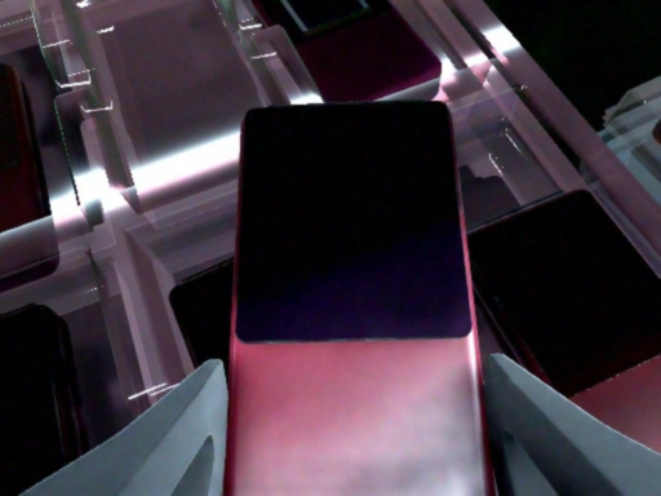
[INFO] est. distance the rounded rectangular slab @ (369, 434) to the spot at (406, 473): 1 cm
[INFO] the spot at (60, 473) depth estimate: 7 cm
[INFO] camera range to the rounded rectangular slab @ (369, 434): 11 cm
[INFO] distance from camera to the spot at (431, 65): 23 cm
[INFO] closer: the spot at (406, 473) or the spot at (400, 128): the spot at (406, 473)
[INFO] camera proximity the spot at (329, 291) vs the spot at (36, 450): the spot at (329, 291)
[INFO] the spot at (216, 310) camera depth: 18 cm
